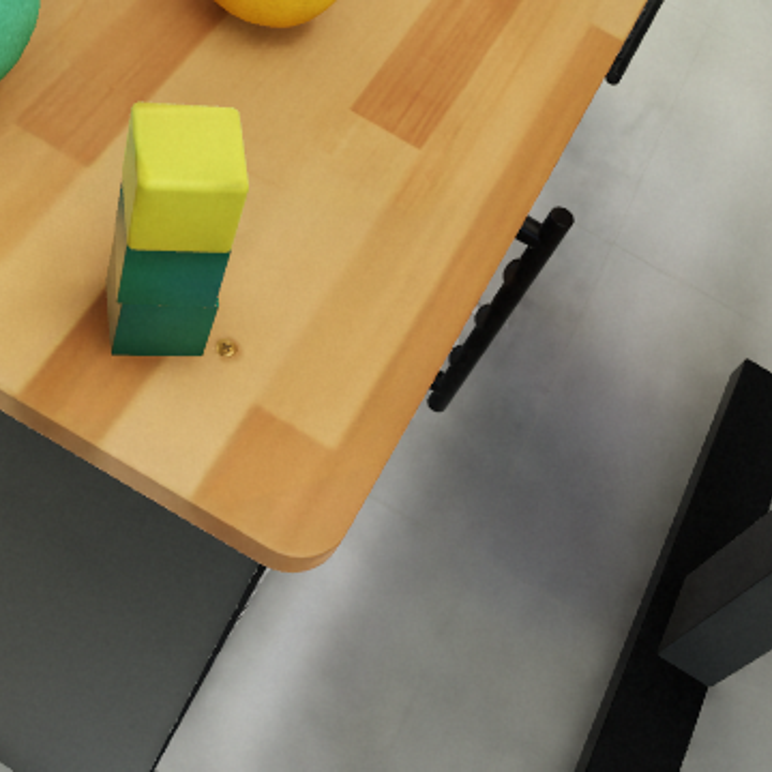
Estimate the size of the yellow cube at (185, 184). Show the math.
Actual size ~ 3.9 cm
Endpoints: (185, 105), (185, 250)
Size in pixels = 250 - 105 = 145 px
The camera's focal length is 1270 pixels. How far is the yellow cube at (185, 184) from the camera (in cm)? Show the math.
Distance from the camera = focal length * actual size / size in pixels = 1270 * 3.9 / 145 = 34.2 cm
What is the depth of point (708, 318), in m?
1.267
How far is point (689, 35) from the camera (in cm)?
149.4
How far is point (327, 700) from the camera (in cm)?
96.3
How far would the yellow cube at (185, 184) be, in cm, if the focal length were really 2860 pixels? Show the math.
Distance from the camera = focal length * actual size / size in pixels = 2860 * 3.9 / 145 = 76.9 cm
